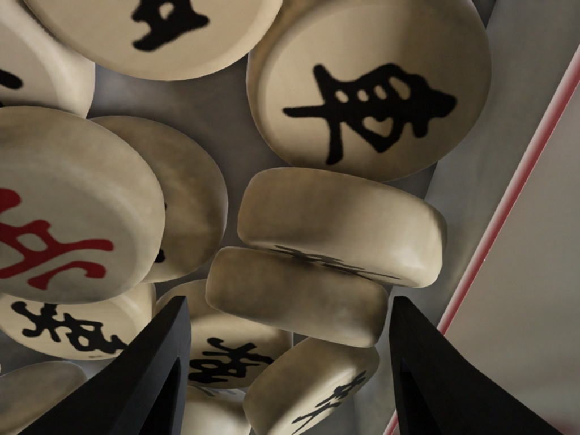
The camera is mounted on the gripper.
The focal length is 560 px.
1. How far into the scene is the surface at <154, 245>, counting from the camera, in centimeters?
Close to 11.3 cm.
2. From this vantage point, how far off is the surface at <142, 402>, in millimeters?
About 101 mm.
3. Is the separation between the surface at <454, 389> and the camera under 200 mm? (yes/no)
yes
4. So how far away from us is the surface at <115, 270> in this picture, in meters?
Around 0.116 m.
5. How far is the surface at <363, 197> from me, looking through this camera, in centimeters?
About 10.5 cm.
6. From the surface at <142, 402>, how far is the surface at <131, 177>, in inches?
Around 1.6 in, point to point.
